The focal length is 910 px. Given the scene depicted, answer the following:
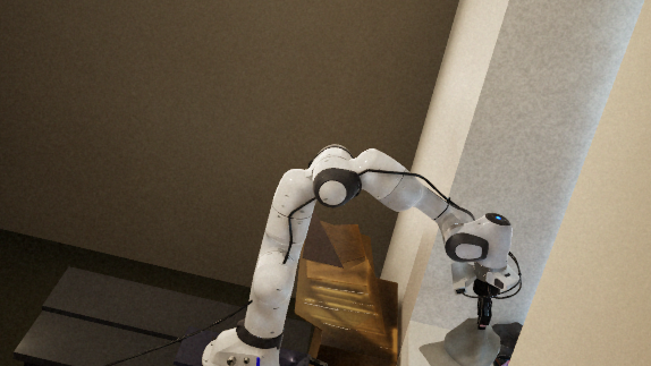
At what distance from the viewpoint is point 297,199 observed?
234.9cm

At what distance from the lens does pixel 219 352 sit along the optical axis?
8.455 feet

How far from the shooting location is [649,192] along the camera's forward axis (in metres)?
1.167

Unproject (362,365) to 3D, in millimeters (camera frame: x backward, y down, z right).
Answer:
(-3057, 610, 123)

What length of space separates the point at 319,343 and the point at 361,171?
95.9 cm

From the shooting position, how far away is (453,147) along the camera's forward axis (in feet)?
9.898

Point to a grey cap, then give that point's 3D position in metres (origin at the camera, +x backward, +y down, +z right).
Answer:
(458, 360), at (-2.513, 0.489, 0.366)

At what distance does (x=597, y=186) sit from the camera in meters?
1.387

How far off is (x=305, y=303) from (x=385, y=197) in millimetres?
994

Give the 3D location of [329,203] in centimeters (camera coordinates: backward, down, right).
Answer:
(-229.2, 5.1, 1.0)

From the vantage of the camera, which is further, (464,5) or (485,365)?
(464,5)

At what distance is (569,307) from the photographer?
1384 millimetres

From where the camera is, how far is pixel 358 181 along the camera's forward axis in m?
2.299

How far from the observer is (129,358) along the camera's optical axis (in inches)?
99.49

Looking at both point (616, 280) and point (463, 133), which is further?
point (463, 133)

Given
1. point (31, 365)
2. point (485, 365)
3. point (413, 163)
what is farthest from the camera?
point (413, 163)

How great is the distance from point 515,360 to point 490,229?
794 millimetres

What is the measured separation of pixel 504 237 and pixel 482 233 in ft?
0.187
